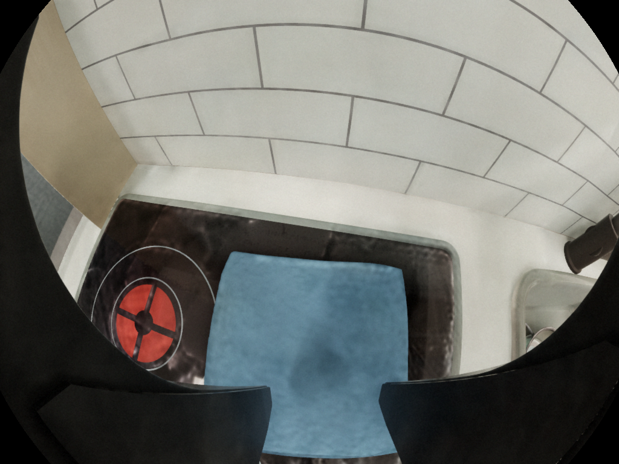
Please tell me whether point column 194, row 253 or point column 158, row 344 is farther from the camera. Point column 194, row 253
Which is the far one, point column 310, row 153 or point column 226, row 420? Point column 310, row 153
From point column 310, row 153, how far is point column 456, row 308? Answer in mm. 137 millimetres
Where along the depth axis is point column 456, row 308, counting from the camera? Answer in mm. 124 millimetres
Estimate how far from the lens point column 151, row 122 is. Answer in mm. 139 millimetres
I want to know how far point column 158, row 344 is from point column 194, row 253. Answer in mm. 62 millimetres
